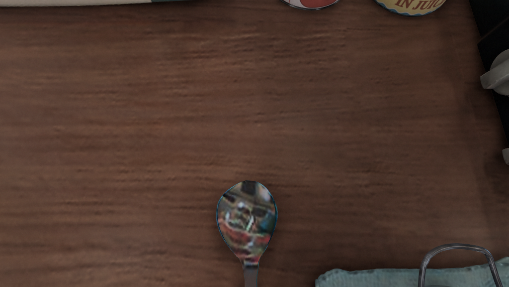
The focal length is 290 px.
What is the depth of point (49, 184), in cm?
16.5
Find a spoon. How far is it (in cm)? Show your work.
Pixel: (255, 226)
Edges: (226, 244), (276, 221)
Apparent size = sqrt((276 - 226)^2 + (244 - 221)^2) = 55 px
Real size ≈ 2.7 cm
Depth = focal length * real size / apparent size = 290 * 2.7 / 55 = 14.2 cm
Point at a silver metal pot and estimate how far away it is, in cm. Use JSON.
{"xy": [489, 256], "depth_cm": 12.6}
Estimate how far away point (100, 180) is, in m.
0.167
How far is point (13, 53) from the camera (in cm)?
18.9
